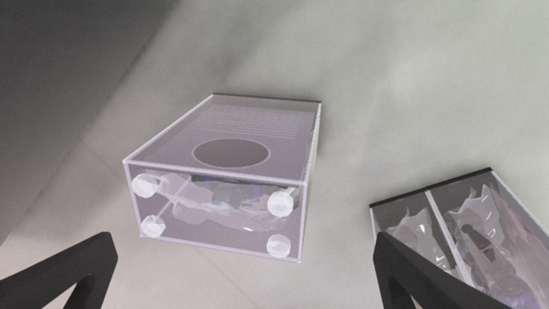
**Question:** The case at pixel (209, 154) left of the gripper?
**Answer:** yes

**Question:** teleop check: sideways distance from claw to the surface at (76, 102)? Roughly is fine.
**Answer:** left: 0.10 meters

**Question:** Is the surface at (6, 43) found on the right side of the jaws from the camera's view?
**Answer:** no

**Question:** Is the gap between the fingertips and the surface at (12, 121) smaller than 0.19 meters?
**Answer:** yes

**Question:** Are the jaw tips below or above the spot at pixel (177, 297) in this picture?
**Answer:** above

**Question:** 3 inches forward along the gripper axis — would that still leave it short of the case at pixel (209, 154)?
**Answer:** no

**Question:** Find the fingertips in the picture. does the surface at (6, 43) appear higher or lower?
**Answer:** higher

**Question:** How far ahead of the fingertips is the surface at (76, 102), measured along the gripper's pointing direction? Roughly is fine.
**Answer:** 0.08 meters

